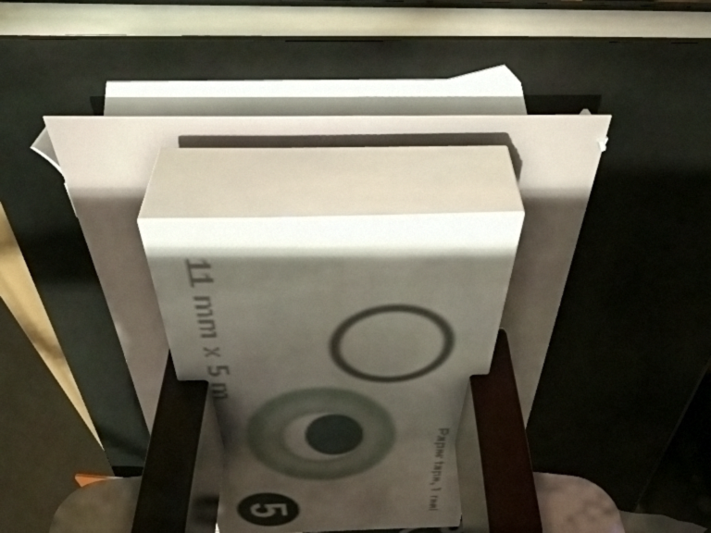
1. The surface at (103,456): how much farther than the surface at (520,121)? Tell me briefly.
Just about 378 mm.
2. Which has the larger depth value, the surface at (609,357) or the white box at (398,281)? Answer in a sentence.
The surface at (609,357) is farther.
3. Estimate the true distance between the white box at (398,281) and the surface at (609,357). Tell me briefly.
~87 mm
